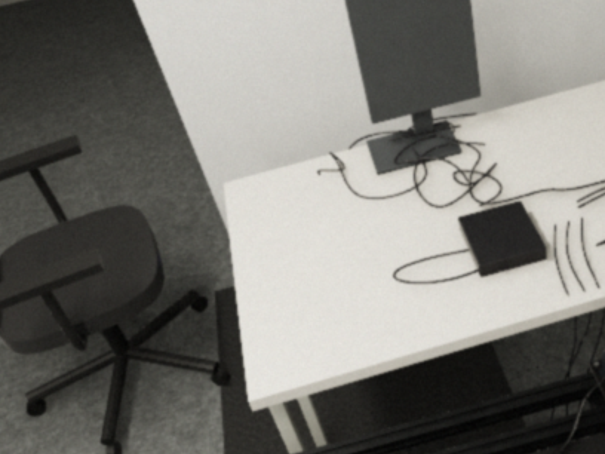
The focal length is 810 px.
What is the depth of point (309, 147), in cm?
258.1
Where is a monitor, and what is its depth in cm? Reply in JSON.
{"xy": [392, 33], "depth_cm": 177.5}
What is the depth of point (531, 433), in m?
1.328
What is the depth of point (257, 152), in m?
2.548
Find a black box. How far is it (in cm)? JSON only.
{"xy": [490, 249], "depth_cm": 161.2}
